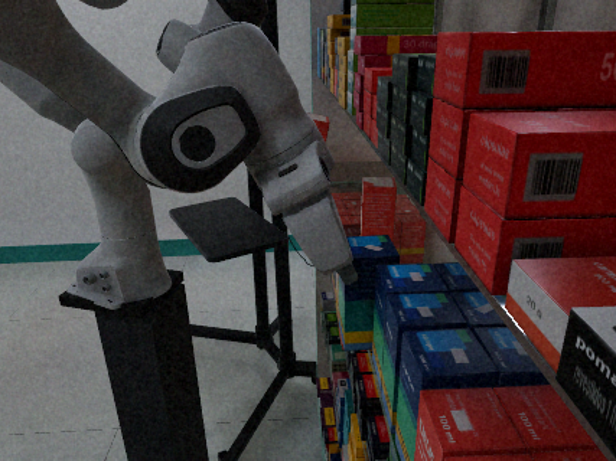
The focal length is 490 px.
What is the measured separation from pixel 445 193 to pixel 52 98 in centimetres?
82.4

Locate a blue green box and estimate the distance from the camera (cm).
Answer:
(384, 285), 50.3 cm

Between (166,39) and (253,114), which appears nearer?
(253,114)

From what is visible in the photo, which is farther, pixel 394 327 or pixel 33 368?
pixel 33 368

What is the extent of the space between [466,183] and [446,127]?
0.044 metres

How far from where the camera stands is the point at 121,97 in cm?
52.8

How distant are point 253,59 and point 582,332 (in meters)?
0.388

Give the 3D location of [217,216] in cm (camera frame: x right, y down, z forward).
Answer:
(-31.4, -4.7, 170.2)

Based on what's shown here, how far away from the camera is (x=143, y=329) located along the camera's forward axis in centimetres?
104.6

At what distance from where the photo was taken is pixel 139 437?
1186mm

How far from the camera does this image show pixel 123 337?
1.074m

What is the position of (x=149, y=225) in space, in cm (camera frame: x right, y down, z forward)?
(-32.9, -1.1, 102.4)

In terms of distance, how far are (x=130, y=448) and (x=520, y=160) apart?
126.6 centimetres

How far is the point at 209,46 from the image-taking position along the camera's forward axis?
0.456m

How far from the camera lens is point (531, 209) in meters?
0.222

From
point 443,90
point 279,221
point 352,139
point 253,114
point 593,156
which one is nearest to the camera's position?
point 593,156

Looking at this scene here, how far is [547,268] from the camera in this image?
0.210m

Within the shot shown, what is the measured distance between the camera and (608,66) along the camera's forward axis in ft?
0.848
